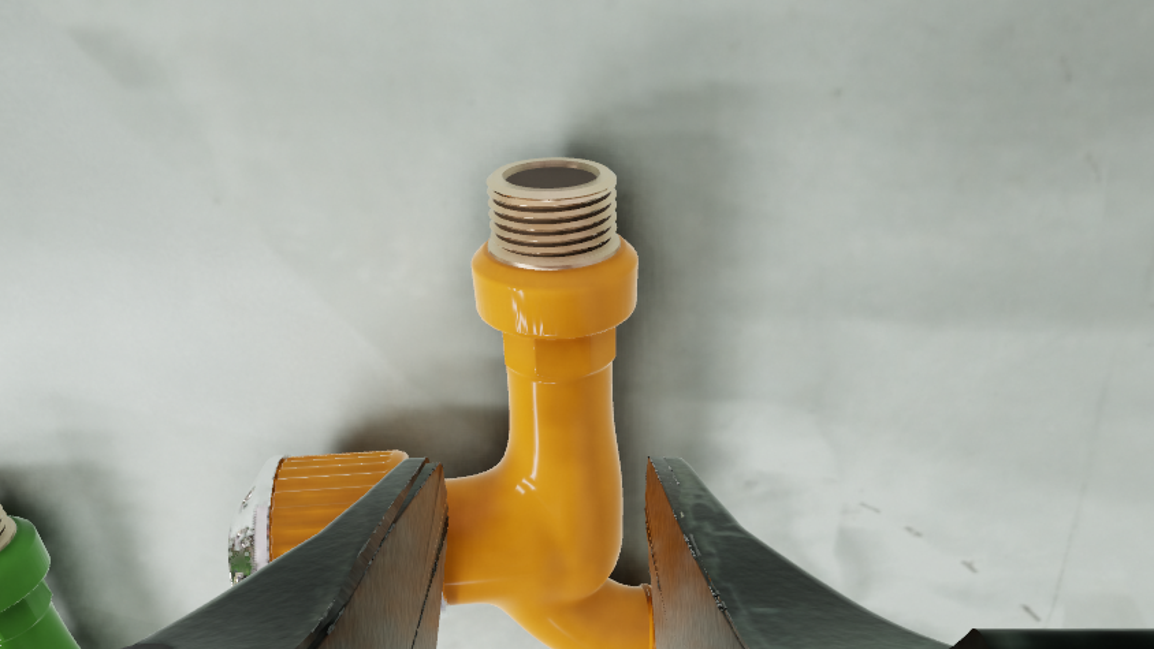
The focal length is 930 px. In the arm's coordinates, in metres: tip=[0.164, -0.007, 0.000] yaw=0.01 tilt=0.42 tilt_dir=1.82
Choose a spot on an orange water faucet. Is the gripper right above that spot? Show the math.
Orange water faucet: pixel (557, 237)
Spot straight below the gripper: (555, 392)
Gap right in the picture ≈ 0.001 m
Gap up in the picture ≈ 0.027 m
Picture right, in the arm's axes = (cos(yaw), sin(yaw)) = (cos(0.01), sin(0.01)) = (1.000, 0.010)
Picture up, in the arm's axes = (-sin(yaw), cos(yaw)) = (-0.010, 1.000)
Move = gap right · picture right + gap up · picture up = 0.001 · (1.000, 0.010) + 0.027 · (-0.010, 1.000) = (0.001, 0.027) m
Goal = tip + move = (0.164, -0.007) + (0.001, 0.027) = (0.165, 0.020) m
Length of the move = √(0.001² + 0.027²) = 0.027 m
Lined up (within 0.02 m)? 0.027 ≥ 0.02, so no
